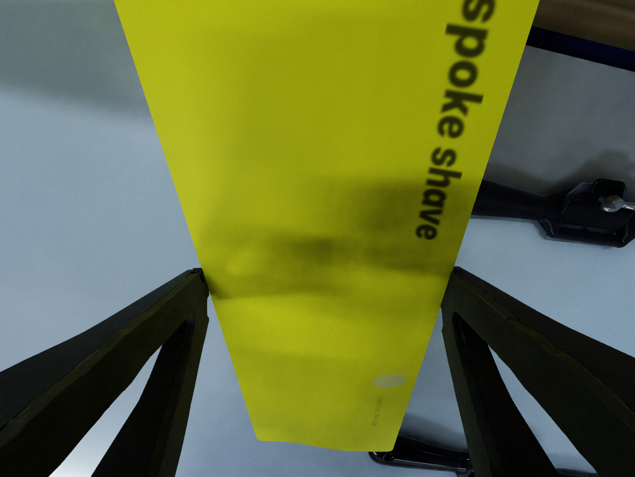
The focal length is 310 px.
If you measured straight from pixel x=532, y=260 to the black spokeshave near x=560, y=210 with a ruler, what would you get?

4 cm

Give the depth of the black spokeshave near x=560, y=210 relative to the camera.

20 cm

From this vantage point, how far off is pixel x=464, y=113?

6 cm

